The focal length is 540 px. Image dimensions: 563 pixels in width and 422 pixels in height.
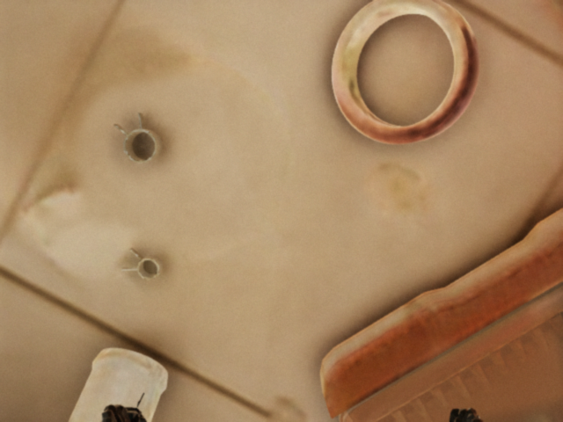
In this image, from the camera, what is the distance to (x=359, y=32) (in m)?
0.215

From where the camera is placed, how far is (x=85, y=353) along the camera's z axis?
0.251 m

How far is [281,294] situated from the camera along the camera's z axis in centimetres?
24.6

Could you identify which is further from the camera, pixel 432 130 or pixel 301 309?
pixel 301 309

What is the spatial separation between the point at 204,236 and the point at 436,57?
0.128 m

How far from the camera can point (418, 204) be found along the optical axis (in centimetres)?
24.0

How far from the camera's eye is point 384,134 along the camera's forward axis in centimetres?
21.5

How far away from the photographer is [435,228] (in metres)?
0.241

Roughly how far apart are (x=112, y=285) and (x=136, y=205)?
39 millimetres

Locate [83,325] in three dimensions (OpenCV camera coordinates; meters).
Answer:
(-0.091, 0.053, 0.249)

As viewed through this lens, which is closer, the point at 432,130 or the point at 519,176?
the point at 432,130

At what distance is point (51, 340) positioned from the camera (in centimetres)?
25.0

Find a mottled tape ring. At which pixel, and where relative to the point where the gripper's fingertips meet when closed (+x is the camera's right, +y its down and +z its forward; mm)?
(363, 20), offset (30, -114, 118)

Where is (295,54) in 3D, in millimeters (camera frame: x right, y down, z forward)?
(6, -67, 233)

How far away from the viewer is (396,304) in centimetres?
24.6

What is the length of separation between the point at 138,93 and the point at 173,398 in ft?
0.459

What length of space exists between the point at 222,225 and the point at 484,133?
0.399 ft

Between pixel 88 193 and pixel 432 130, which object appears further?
pixel 88 193
